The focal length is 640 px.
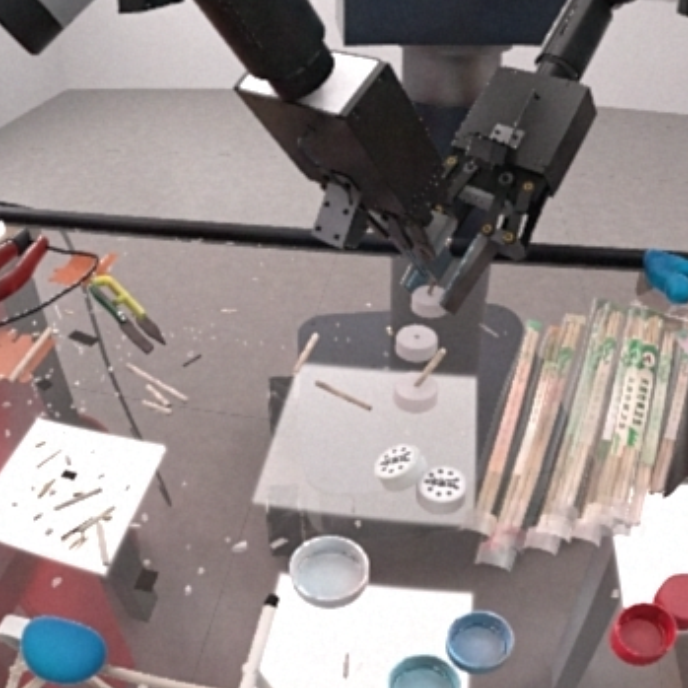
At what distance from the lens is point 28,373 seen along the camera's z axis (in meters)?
0.456

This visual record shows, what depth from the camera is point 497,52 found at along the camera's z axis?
71.8cm

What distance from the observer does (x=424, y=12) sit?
668 millimetres

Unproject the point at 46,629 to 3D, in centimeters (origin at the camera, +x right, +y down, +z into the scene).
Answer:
(-10.9, 11.0, 20.9)

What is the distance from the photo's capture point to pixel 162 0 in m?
0.679

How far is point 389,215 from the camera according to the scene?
389mm

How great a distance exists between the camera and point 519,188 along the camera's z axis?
0.485m

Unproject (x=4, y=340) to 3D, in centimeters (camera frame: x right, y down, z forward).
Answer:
(-28.1, 0.7, 48.7)

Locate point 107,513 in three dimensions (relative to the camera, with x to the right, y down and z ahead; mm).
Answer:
(-138, 104, 356)

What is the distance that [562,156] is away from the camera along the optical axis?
48.4 cm

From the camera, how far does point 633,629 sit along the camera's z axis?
0.939ft

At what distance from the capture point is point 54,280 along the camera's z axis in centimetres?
55.8
